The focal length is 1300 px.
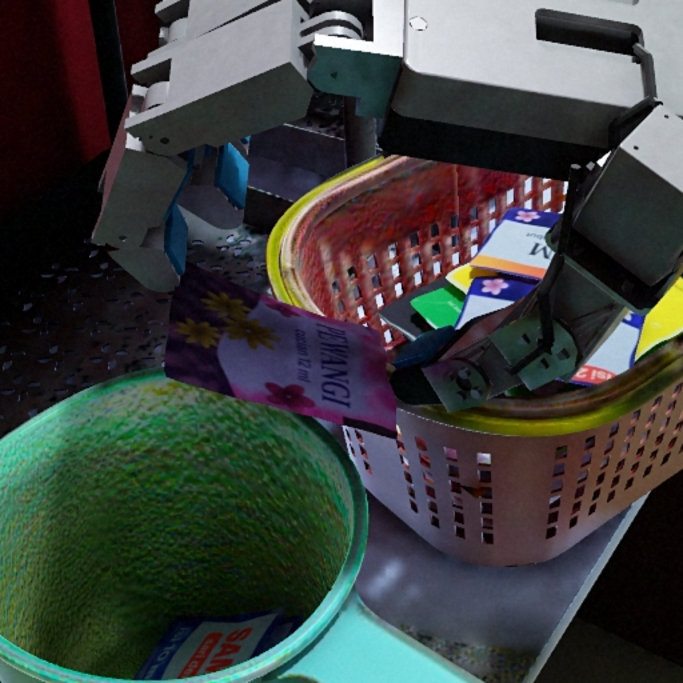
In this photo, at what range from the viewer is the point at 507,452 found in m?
0.528

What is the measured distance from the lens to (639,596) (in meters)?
1.350

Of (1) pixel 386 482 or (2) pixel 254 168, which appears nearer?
(1) pixel 386 482

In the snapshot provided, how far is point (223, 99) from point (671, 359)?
0.729 ft

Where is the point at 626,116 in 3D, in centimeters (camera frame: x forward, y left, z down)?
(37.6, -8.2, -6.5)

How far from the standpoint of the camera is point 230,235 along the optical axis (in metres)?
0.807

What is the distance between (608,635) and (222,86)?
1150mm

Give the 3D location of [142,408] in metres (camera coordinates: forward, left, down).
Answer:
(0.519, 0.080, 0.027)

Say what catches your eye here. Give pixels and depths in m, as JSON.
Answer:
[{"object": "teal water dipper", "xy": [110, 539], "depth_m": 0.546}, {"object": "pink basket", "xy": [559, 422], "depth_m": 0.489}]

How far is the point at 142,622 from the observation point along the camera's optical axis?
57.3 cm

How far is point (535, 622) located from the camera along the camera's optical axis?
1.900 feet

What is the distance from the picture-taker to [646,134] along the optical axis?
360 millimetres

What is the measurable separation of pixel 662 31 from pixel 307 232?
0.769 feet

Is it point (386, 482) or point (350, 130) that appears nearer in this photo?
point (386, 482)

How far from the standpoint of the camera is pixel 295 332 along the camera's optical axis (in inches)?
18.88

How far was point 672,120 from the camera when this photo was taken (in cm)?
36.4

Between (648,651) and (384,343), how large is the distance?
0.856 m

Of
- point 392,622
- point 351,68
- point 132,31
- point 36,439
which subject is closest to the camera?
point 351,68
